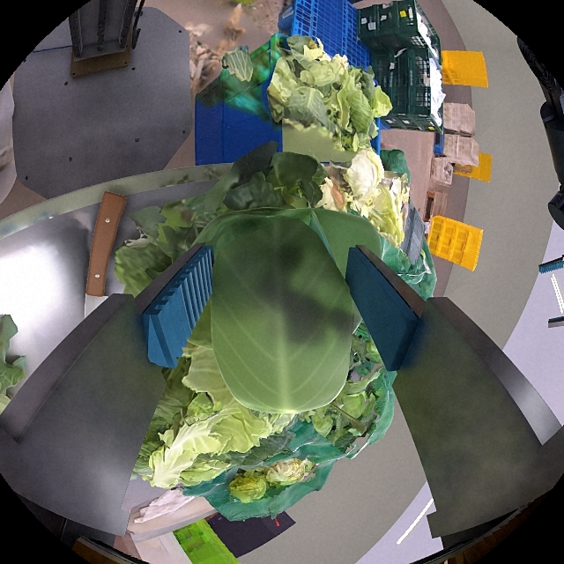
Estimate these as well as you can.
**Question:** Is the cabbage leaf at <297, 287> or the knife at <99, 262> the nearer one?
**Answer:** The closer one is the cabbage leaf.

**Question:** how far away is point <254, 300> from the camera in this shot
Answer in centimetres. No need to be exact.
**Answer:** Maybe 8 cm.

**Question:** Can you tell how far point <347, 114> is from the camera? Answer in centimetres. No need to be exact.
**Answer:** The camera is 54 cm from point <347, 114>.

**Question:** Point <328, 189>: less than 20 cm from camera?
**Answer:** no

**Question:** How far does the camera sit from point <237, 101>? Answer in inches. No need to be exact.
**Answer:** 23 in, roughly.

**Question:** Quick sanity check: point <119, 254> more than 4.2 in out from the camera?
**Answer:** yes

